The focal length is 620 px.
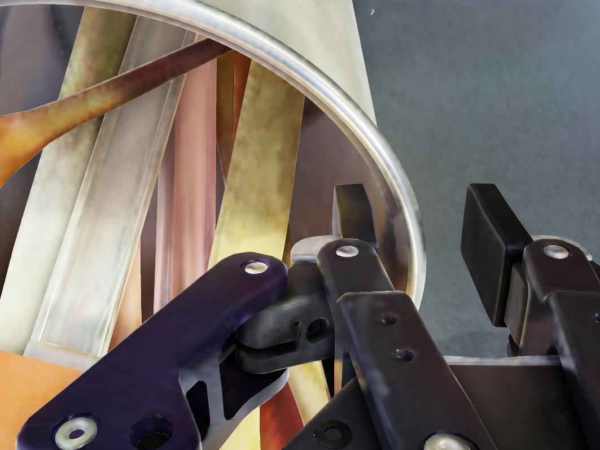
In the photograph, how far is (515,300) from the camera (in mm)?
132

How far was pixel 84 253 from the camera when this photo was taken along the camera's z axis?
6.80 inches

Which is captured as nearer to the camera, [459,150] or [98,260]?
[98,260]

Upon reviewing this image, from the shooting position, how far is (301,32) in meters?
0.14

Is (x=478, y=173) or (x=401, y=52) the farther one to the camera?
(x=478, y=173)

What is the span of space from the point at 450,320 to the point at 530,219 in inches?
3.48

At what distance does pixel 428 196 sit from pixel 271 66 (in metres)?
0.23

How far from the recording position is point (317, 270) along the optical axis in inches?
5.09

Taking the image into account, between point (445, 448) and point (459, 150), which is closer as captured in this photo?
point (445, 448)

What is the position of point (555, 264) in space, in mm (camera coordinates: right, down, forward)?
(49, 8, 119)

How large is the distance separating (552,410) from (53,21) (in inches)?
9.94

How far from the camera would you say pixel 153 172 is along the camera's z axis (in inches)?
7.14

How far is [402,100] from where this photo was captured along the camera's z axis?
0.952ft

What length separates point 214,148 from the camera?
206mm

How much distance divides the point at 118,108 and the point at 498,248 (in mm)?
118

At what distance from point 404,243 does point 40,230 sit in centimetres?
10.9

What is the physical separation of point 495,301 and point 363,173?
7.7 cm

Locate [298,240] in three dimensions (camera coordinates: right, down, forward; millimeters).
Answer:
(0, 6, 234)

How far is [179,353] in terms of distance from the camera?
3.79 inches

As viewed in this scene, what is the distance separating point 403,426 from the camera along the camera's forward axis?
7.6 centimetres

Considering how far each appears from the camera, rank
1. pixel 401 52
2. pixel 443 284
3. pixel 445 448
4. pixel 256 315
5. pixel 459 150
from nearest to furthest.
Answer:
1. pixel 445 448
2. pixel 256 315
3. pixel 401 52
4. pixel 459 150
5. pixel 443 284

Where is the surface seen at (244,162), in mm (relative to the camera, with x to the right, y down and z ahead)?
(-16, -18, 177)

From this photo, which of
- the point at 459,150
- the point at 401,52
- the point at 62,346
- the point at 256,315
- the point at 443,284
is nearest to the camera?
the point at 256,315
